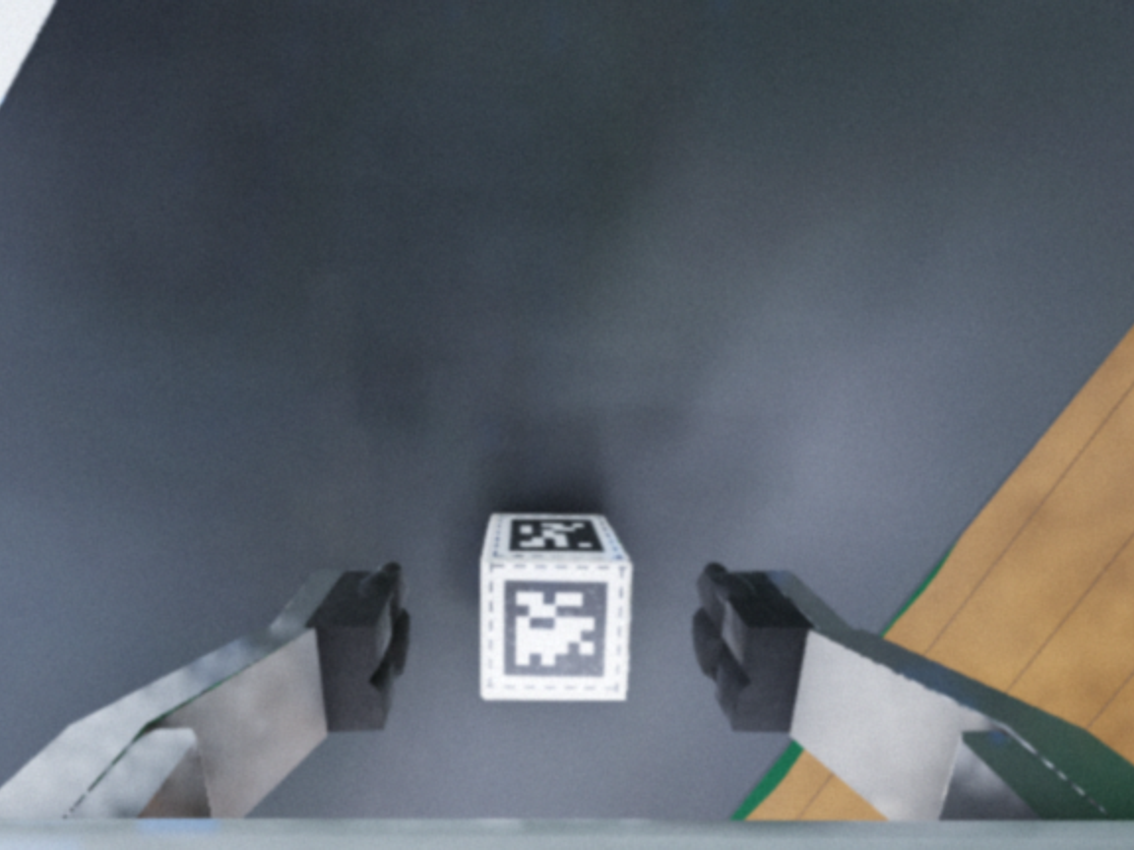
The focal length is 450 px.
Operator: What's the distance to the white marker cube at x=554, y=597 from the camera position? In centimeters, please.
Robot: Its depth is about 8.8 centimeters.
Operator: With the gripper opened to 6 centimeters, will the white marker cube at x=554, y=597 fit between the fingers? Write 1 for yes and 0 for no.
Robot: 1
